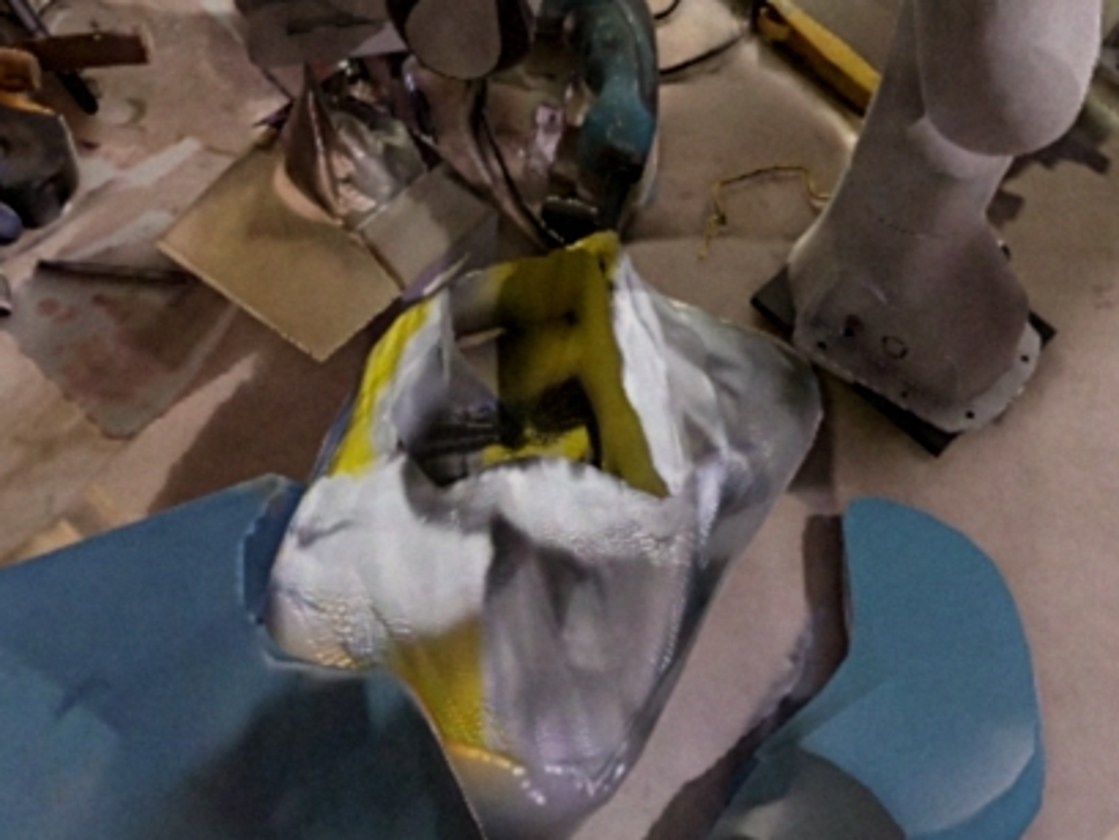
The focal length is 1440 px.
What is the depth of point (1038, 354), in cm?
120.8
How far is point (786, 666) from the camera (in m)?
1.071
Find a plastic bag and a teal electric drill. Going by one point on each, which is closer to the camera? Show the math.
Plastic bag: pixel (589, 420), depth: about 106.1 cm
Teal electric drill: pixel (616, 151), depth: about 120.2 cm
Comparison: 106.1 < 120.2
Closer to the camera: plastic bag
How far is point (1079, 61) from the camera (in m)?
0.848
